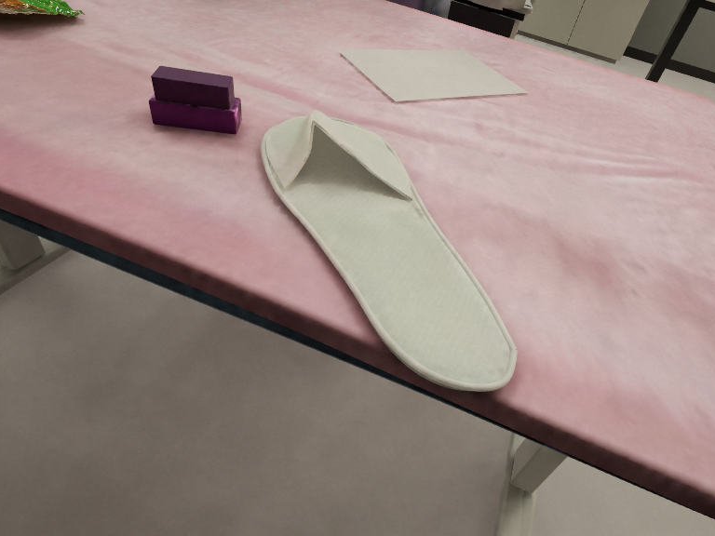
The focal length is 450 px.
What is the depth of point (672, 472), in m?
0.228
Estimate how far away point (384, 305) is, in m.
0.264
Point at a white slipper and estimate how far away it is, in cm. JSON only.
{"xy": [331, 196], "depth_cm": 33.4}
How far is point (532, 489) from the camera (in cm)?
90.8
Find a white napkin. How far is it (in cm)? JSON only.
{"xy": [416, 82], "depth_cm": 54.7}
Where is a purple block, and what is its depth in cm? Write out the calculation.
Location: (195, 101)
Endpoints: (192, 129), (199, 71)
Apparent span = √((199 - 192)² + (129 - 71)²) = 58 px
True span ≈ 4.6 cm
Distance from the camera = focal length × true span / apparent span = 450 × 4.6 / 58 = 35.7 cm
